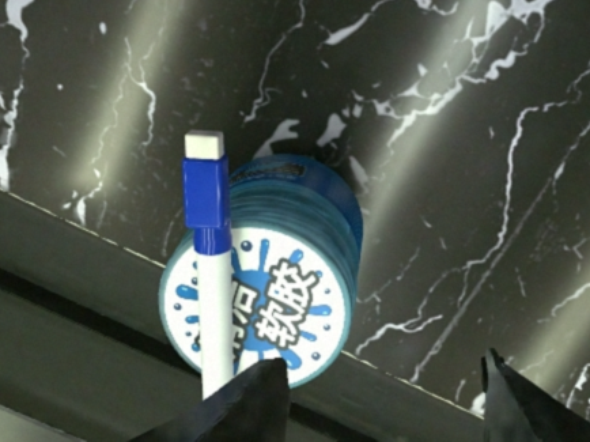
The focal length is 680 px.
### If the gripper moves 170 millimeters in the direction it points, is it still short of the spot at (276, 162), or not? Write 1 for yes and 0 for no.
0

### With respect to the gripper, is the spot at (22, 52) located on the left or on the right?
left

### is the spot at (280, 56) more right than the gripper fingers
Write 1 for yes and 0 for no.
0

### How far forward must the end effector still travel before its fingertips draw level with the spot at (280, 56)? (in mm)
155 millimeters

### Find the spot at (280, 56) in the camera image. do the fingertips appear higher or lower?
lower

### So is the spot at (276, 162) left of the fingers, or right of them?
left

